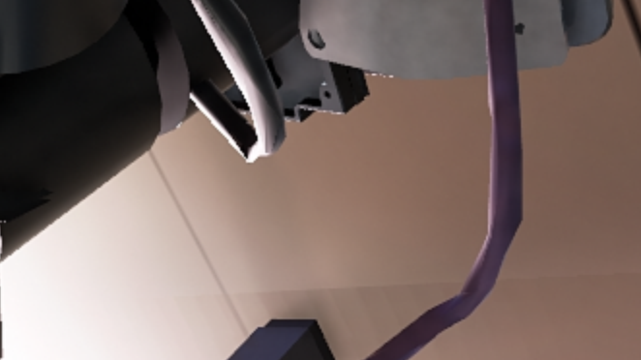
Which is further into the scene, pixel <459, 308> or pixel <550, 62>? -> pixel <550, 62>
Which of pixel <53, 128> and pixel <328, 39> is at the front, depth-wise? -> pixel <53, 128>
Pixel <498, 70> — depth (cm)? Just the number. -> 21.3
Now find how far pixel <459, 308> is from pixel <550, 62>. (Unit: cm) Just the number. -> 7.4
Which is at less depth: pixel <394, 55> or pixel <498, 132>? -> pixel <498, 132>
